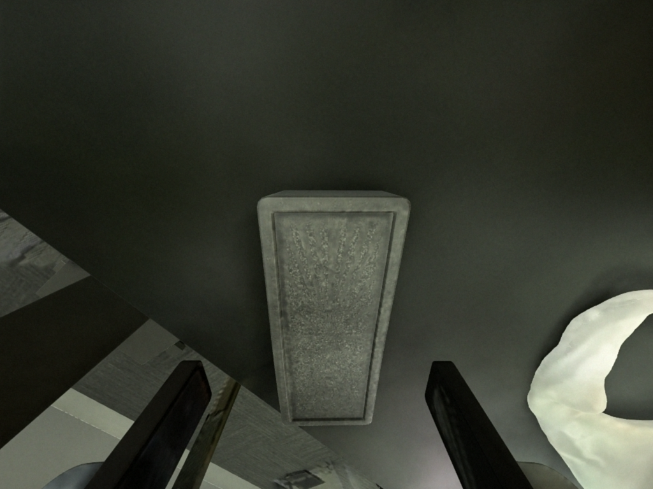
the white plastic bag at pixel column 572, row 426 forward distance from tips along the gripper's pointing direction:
18 mm.
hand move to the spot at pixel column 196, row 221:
59 mm left, 52 mm up and 28 mm forward.
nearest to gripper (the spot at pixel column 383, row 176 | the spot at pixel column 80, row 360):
The spot at pixel column 383, row 176.
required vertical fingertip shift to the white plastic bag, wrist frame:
92 mm down.
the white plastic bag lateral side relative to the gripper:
Right.
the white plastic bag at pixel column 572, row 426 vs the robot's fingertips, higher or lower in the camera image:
Lower.
